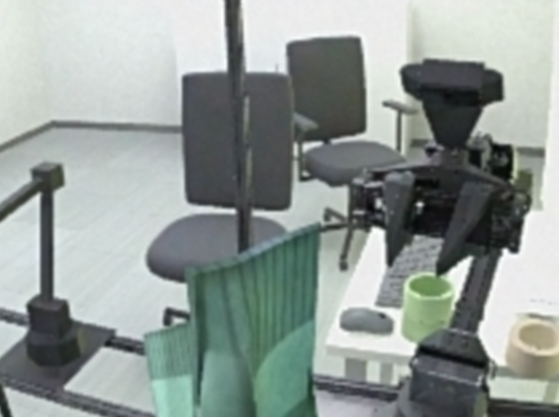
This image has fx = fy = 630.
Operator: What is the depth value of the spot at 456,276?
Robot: about 52.5 inches
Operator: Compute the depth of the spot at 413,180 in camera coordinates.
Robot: about 20.3 inches
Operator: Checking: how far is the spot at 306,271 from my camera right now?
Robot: about 7.9 inches
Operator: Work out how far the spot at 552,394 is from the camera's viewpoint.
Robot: about 68.6 inches
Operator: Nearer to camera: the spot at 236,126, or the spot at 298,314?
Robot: the spot at 298,314
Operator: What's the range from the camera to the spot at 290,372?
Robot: about 7.8 inches
